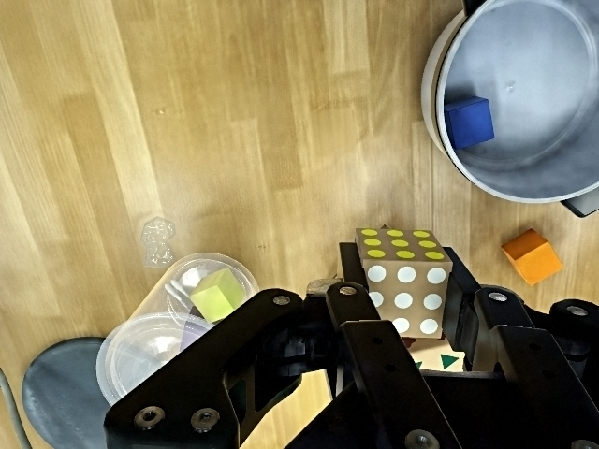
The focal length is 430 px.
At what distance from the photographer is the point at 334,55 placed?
28.6cm

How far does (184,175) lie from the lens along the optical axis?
31.8 cm

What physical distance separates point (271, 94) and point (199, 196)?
9.2 cm

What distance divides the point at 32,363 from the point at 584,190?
1.440ft

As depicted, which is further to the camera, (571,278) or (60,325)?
(60,325)

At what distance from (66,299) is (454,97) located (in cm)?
33.8

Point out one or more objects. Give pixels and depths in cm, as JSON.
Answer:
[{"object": "lamp cord", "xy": [4, 387], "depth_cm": 35.7}, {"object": "orange cube", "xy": [524, 247], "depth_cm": 31.0}]

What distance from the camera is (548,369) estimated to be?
0.277ft

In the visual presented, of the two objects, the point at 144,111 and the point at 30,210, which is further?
the point at 30,210

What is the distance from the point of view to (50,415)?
39.4 centimetres

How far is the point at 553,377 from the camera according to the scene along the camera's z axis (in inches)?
3.28

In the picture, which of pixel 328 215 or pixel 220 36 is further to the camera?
pixel 328 215

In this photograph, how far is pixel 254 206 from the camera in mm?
325

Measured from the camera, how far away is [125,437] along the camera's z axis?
2.85 inches

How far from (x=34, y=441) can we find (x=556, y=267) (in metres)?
0.485

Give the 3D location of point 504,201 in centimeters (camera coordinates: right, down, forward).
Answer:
(14.9, -1.7, 31.7)

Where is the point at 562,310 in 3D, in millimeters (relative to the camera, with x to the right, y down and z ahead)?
(69, 22, 114)

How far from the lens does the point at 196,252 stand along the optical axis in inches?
13.40
